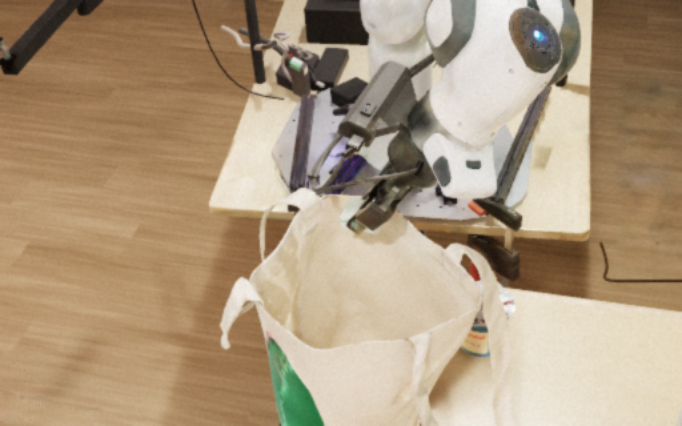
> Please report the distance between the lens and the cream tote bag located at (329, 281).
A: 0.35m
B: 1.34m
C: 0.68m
B
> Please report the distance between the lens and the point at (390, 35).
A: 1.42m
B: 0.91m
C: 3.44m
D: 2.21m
A
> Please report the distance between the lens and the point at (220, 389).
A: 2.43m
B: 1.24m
A
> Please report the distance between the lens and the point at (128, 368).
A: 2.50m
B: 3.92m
A
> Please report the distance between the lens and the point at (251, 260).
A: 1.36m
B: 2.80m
B
